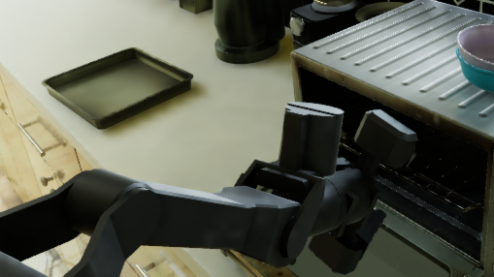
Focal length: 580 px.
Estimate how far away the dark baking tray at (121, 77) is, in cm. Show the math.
Actual span ≈ 25.2 cm
Opposite edges: (67, 107), (175, 65)
Span in the image = sqrt((175 - 67)^2 + (107 - 65)^2) = 116 px
Distance = focal length * actual span / span in the image = 580 * 25.2 / 116 = 126.0 cm
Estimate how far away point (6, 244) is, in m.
0.34
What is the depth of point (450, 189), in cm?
83.2
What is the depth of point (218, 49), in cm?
143.3
